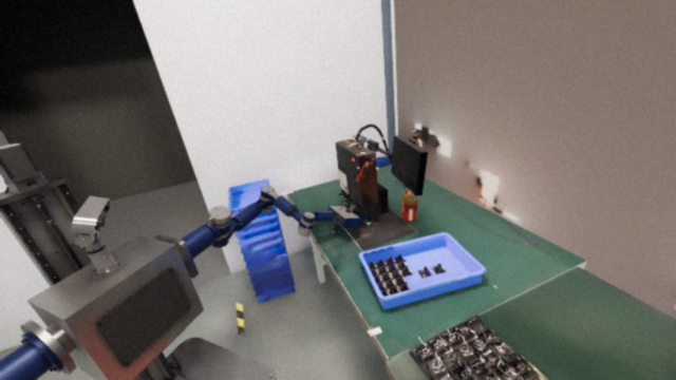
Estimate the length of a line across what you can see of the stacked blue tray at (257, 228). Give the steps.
True size ≈ 26.8 cm
Edge pixels: (236, 236), (277, 219)
Size in pixels = √((277 - 236)² + (236 - 219)²) = 44 px
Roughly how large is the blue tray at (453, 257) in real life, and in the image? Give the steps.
True size ≈ 37.7 cm
Edge pixels: (370, 281), (470, 253)
Size in pixels = √((470 - 370)² + (281 - 253)²) = 104 px
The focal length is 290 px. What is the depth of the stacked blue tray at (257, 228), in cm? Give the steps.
Distance = focal length × true size / size in pixels = 290 × 26.8 / 44 = 176.6 cm
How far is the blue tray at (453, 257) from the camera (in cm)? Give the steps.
Distance = focal length × true size / size in pixels = 290 × 37.7 / 104 = 105.1 cm
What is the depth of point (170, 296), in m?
0.843
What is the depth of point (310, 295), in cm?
205.0
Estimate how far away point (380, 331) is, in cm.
86.5
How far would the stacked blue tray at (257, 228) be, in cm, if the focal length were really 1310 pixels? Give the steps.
Distance = focal length × true size / size in pixels = 1310 × 26.8 / 44 = 797.9 cm
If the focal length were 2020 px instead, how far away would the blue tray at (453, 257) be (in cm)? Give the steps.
Distance = focal length × true size / size in pixels = 2020 × 37.7 / 104 = 732.2 cm
